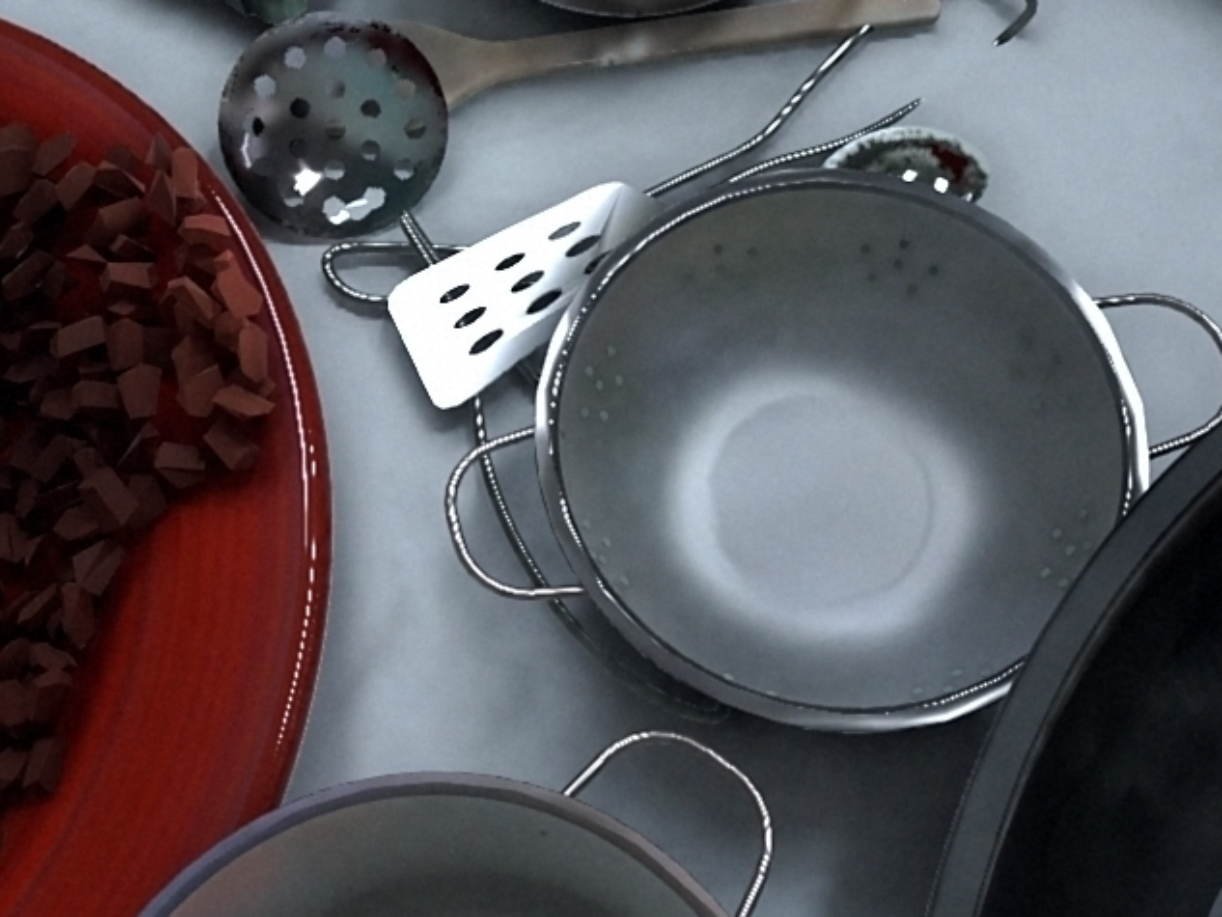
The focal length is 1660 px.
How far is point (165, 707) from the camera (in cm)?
27.1
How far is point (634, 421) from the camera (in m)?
0.30
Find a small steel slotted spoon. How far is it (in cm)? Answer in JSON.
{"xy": [313, 35], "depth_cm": 33.7}
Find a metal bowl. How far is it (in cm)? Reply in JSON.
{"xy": [749, 518], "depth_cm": 29.4}
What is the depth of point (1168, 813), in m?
0.27
